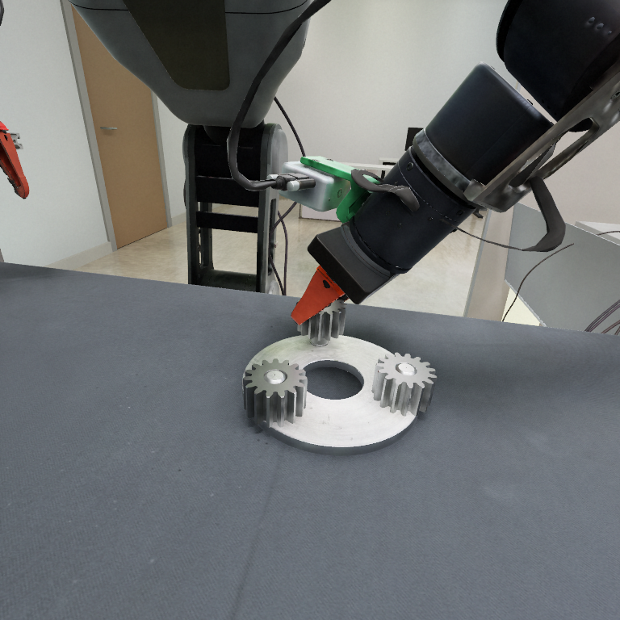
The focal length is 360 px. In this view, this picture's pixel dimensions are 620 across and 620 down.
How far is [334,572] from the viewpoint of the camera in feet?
0.537

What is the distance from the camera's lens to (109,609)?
5.79 inches

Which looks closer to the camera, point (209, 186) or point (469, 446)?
point (469, 446)

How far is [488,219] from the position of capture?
1.923 m

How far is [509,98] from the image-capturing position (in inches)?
6.64

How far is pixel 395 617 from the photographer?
0.491 ft

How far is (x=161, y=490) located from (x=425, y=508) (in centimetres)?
14.4

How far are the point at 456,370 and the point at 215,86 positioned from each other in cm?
51.6

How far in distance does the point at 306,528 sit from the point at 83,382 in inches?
7.93

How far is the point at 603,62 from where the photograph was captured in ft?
0.479

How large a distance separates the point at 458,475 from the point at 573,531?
5.8 cm

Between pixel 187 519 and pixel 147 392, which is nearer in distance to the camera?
pixel 187 519

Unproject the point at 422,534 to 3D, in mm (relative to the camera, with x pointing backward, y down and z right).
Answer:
(-182, 114, 57)

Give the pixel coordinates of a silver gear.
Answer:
(403,399)

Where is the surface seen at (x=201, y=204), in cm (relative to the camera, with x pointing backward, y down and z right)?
(-76.5, -22.4, -23.1)

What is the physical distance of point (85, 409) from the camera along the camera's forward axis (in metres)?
0.248

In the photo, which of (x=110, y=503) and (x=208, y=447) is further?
(x=208, y=447)

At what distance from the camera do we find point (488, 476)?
0.215 meters
